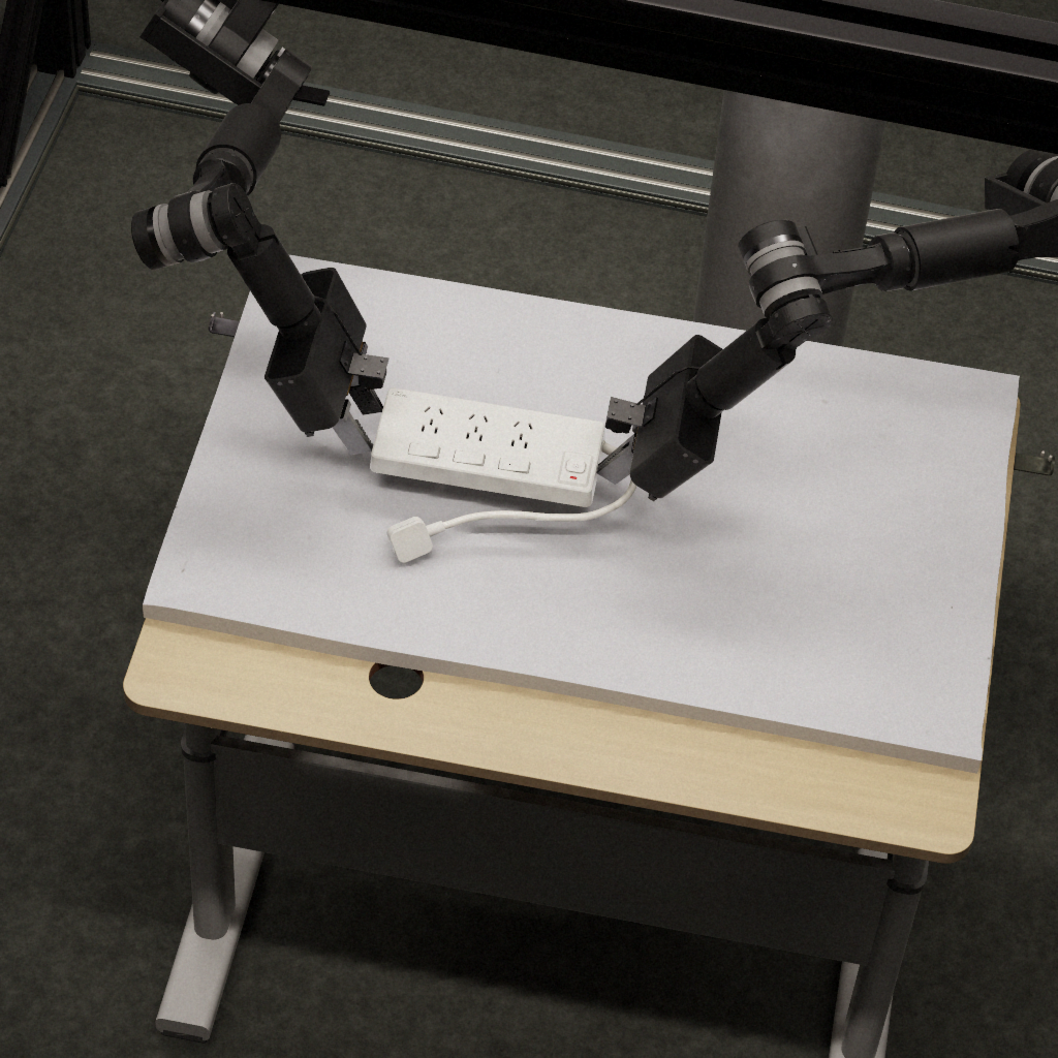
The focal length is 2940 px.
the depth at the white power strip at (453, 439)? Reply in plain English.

2.85 metres, roughly.

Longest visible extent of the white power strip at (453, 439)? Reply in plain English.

I'd say 0.22 metres.

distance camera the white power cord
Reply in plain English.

I'd estimate 2.81 metres.

